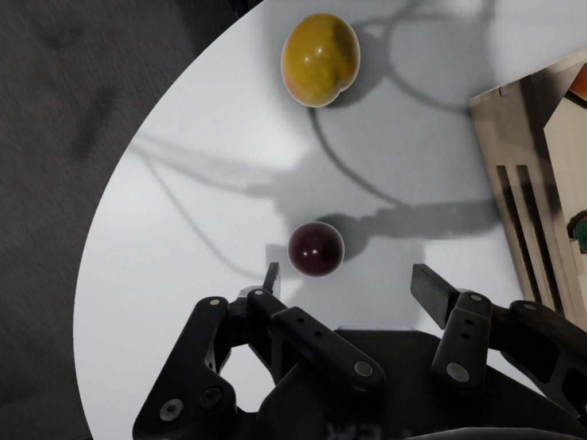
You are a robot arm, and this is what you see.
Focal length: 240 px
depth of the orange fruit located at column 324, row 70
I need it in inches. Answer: 6.5
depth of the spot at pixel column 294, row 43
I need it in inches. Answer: 6.5
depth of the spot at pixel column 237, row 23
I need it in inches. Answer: 8.1
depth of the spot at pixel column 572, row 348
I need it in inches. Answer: 3.1
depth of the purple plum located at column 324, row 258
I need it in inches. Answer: 7.8
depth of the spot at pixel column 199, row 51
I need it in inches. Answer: 34.6
